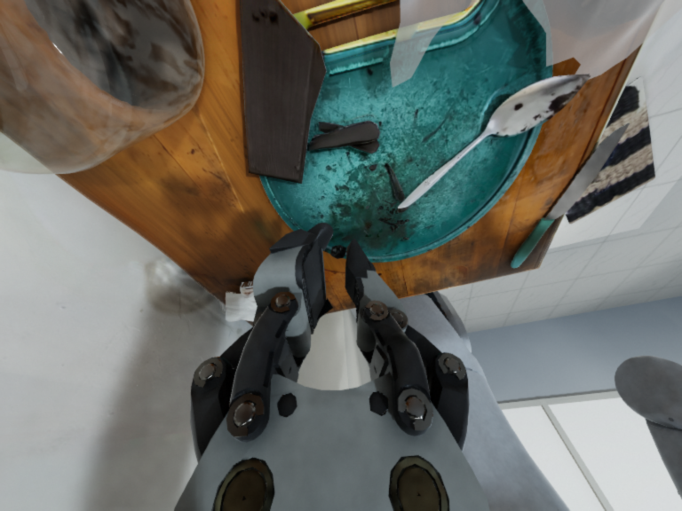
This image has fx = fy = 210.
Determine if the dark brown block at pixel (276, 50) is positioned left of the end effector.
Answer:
Yes
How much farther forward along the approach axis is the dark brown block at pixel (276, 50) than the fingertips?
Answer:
13 centimetres
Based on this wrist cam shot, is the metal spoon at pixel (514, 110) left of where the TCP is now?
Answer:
No
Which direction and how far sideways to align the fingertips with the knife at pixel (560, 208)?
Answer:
Right: 32 centimetres
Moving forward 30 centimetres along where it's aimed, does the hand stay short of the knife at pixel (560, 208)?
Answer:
No
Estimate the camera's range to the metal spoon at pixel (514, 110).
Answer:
20 centimetres
